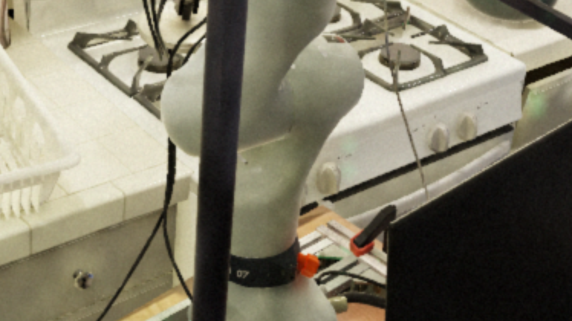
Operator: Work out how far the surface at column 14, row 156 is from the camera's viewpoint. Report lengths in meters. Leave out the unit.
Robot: 1.70
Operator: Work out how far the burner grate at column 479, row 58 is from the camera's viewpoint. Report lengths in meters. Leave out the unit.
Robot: 2.10
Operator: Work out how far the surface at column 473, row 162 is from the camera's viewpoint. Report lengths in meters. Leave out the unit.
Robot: 2.08
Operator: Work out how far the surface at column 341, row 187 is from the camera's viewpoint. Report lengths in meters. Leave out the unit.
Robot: 1.89
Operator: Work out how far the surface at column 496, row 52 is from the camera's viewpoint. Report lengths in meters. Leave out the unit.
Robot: 2.15
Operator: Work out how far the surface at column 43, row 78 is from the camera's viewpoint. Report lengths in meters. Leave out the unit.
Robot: 1.90
